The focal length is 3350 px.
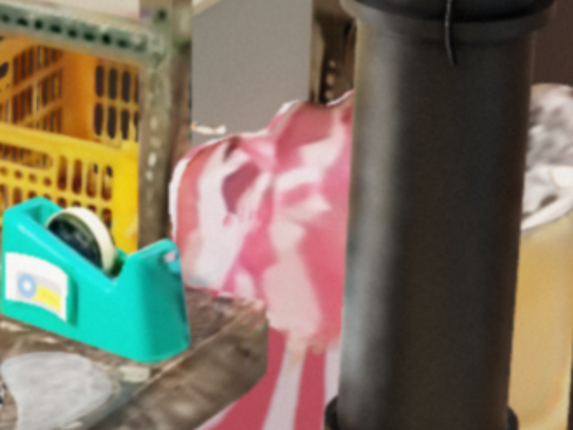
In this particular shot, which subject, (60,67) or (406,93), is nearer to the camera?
(406,93)

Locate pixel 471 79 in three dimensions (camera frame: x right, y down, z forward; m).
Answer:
(0.140, -0.103, 2.551)

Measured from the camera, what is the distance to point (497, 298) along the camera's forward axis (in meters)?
2.640

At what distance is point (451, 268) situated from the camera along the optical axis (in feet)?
8.555

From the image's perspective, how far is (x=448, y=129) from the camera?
256.4 centimetres

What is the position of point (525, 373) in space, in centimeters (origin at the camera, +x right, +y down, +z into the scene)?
(28.6, 19.0, 401.4)

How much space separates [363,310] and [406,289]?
0.049 m

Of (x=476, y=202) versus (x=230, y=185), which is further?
(x=230, y=185)

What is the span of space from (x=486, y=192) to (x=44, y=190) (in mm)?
970

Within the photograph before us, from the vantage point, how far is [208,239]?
3.365 meters

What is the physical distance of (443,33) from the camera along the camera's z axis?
252.1cm

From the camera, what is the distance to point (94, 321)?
317.7 cm

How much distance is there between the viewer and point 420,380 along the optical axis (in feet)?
8.669

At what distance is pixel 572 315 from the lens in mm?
4087

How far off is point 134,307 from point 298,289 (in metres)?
0.332

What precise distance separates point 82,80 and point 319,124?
1.353 ft

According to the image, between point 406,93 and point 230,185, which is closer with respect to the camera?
point 406,93
